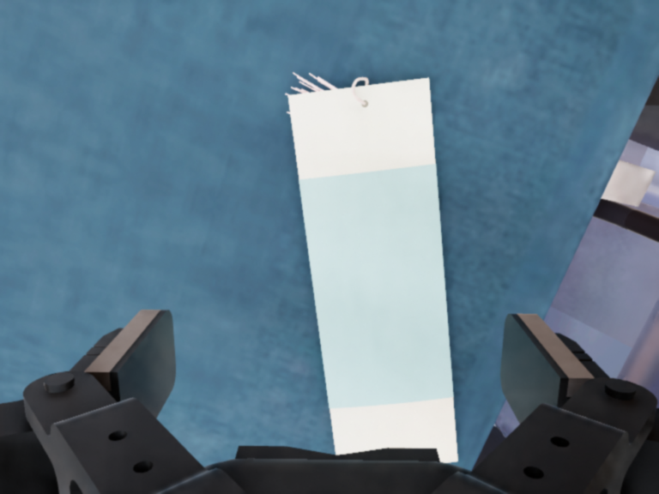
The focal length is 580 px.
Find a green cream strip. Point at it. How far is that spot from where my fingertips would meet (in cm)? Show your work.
Where the fingertips would meet: pixel (337, 336), depth: about 15.6 cm
Green cream strip: pixel (396, 217), depth: about 29.4 cm
Ahead = object depth - fingertip depth = 29.4 - 15.6 = 13.8 cm
Right of the fingertips: about 3.2 cm
Down from the fingertips: about -3.9 cm
Total distance = sqrt(ahead^2 + right^2 + down^2) = sqrt(13.8^2 + 3.2^2 + (-3.9)^2) = 14.7 cm
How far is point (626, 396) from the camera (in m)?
0.101
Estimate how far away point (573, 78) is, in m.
0.278
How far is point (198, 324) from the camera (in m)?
0.316
